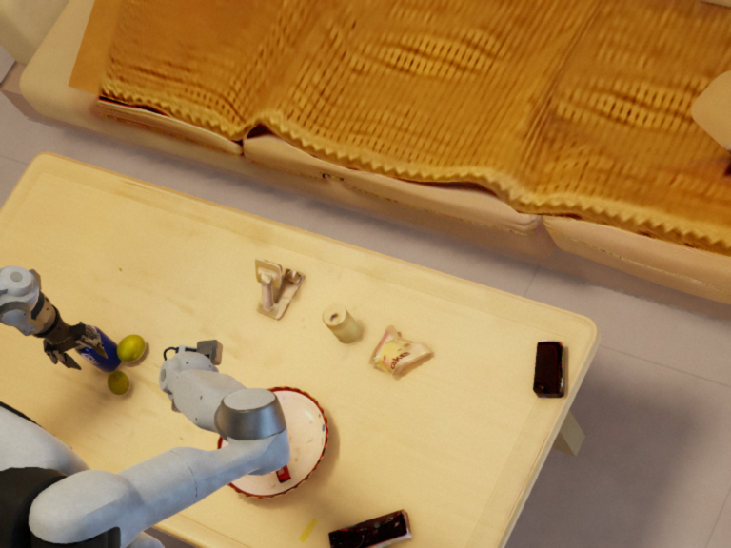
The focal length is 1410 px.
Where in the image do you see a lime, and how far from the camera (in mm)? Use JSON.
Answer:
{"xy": [125, 352], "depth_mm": 2935}

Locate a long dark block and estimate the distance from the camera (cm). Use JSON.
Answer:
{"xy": [367, 537], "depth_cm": 256.2}

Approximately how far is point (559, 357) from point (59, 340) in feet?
3.12

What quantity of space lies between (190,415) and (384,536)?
470mm

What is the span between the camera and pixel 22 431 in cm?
199.3

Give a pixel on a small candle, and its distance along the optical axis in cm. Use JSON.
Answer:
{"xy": [336, 312], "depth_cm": 274.9}

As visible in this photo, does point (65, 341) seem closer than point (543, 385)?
No

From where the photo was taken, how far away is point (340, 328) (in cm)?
274.6

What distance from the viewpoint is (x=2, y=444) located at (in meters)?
1.97

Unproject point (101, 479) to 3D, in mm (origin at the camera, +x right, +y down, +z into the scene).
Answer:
(-360, 280, 1929)

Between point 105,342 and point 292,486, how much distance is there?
55.0 centimetres

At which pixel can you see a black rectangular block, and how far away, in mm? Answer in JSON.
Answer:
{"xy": [554, 360], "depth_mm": 2594}

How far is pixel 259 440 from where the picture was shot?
6.935 feet

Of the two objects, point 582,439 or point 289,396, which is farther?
point 582,439

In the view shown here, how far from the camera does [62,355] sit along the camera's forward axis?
2.80m

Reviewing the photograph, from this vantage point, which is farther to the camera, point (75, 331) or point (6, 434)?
point (75, 331)

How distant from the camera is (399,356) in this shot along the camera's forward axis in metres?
2.70

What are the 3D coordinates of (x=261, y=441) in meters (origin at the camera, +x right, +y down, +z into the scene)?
(-0.156, 0.251, 2.113)

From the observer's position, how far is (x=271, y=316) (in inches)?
113.80

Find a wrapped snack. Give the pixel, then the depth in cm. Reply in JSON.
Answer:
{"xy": [393, 359], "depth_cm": 269.7}

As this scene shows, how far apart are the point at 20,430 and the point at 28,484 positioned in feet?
0.36

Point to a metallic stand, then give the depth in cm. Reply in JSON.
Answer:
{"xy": [283, 284], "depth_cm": 291.8}

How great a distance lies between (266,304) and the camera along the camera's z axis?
2.89 meters
